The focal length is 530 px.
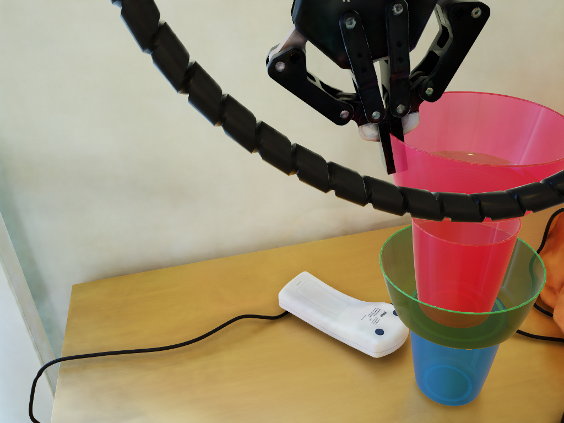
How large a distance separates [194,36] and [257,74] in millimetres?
78

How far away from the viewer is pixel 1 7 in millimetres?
488

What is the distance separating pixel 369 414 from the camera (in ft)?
1.47

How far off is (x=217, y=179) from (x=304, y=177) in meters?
0.45

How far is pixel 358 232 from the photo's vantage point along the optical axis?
71.7 cm

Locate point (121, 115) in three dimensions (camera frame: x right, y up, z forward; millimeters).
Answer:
(-170, 102, 563)

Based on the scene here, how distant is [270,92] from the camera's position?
1.939ft

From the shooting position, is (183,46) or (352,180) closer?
(183,46)

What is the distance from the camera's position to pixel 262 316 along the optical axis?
54.6cm

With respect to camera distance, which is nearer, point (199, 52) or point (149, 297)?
point (199, 52)

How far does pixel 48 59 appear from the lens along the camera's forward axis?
0.52 m

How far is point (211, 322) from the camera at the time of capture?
55.4cm

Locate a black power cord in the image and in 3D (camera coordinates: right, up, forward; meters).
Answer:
[126, 352], at (-0.147, -0.134, 0.507)

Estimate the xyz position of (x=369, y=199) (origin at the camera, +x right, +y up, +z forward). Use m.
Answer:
(0.032, 0.004, 0.197)

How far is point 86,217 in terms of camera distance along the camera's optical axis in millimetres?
609

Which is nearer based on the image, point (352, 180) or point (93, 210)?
point (352, 180)

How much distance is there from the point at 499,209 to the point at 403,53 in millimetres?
129

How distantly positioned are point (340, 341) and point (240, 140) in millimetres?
379
